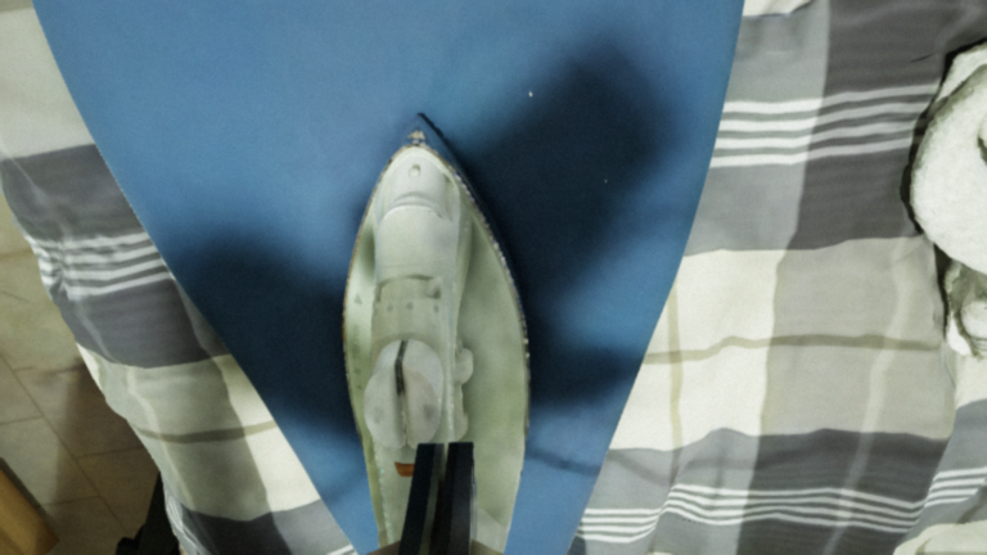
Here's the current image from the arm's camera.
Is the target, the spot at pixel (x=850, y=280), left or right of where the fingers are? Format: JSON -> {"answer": "right"}
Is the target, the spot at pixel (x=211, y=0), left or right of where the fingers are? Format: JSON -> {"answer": "left"}
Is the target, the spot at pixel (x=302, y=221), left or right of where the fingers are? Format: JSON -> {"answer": "left"}
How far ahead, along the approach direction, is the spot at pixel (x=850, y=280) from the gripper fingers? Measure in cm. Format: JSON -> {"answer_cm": 18.3}
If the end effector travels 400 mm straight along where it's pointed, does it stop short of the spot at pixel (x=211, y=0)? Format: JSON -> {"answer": false}
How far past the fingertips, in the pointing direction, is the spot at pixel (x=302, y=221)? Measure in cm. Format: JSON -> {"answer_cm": 15.7}
